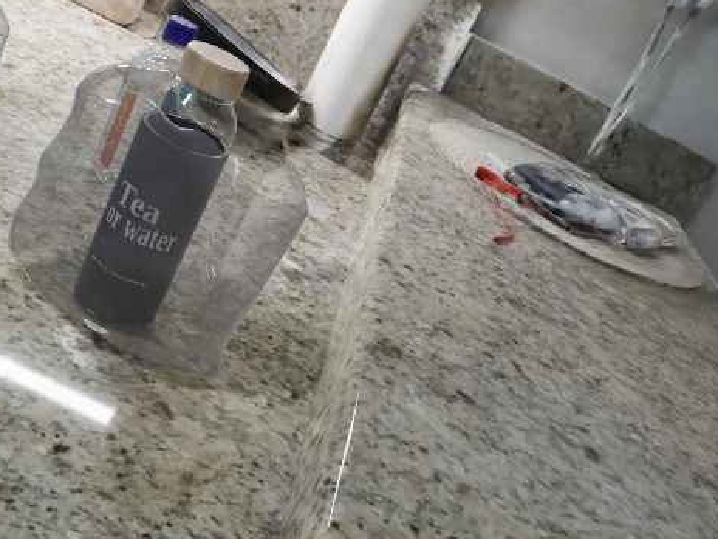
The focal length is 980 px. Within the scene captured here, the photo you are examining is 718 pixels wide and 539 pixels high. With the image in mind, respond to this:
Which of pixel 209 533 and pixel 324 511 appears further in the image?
pixel 209 533

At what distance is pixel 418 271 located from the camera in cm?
87.0

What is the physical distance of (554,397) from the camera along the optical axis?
77.4 centimetres

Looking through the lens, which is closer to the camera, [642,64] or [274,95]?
[274,95]

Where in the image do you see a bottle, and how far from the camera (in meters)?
[188,99], 0.717 meters

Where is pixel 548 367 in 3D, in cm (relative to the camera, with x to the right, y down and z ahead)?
(15.8, 8.2, 82.0)

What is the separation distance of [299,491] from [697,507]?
295mm

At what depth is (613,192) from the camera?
1369mm

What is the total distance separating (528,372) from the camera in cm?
79.2

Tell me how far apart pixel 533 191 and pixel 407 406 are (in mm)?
635

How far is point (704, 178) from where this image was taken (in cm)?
161.7

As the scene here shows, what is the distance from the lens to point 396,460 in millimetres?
584

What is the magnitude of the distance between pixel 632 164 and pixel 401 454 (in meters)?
1.145

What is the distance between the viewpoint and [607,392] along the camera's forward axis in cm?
83.3

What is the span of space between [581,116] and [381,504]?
1.178 metres

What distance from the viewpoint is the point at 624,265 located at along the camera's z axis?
119.5 centimetres

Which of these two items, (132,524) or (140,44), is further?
(140,44)

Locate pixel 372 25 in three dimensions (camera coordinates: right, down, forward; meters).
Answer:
(0.018, -0.347, 1.413)

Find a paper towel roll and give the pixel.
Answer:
(365,76)
